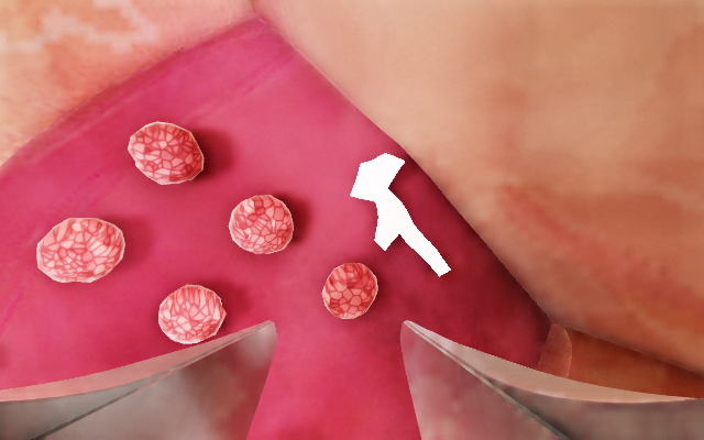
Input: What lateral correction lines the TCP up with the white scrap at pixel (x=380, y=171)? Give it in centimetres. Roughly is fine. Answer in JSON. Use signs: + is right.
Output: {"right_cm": 2}
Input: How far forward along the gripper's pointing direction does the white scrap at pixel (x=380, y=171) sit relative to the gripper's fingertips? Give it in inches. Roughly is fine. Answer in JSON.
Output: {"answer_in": 2}
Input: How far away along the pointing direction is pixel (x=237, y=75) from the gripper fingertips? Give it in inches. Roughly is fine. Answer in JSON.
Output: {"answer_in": 3}
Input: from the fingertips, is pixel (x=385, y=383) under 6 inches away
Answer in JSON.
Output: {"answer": true}
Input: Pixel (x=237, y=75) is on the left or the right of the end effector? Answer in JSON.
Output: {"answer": "left"}
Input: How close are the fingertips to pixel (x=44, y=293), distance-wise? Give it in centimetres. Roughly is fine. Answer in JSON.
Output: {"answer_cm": 14}
